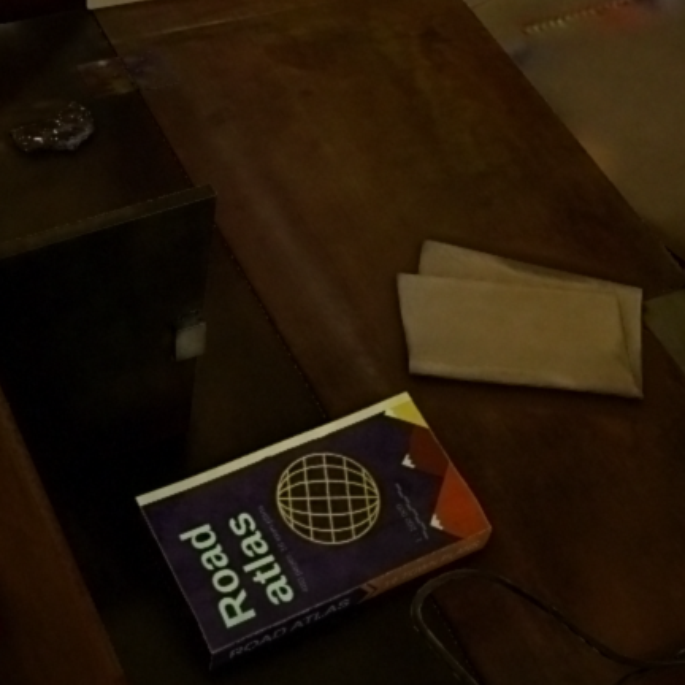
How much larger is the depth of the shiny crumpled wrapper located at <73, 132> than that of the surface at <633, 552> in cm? 12.2 cm behind.
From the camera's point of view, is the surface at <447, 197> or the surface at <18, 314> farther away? My answer is the surface at <447, 197>.
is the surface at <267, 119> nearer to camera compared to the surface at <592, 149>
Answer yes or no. yes
